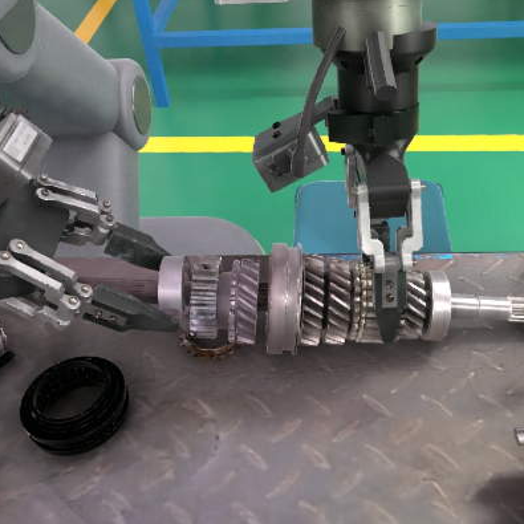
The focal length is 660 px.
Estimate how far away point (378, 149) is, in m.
0.388
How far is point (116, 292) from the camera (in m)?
0.417
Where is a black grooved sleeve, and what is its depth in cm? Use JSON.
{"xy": [77, 437], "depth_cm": 40.7}
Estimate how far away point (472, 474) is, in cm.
39.9
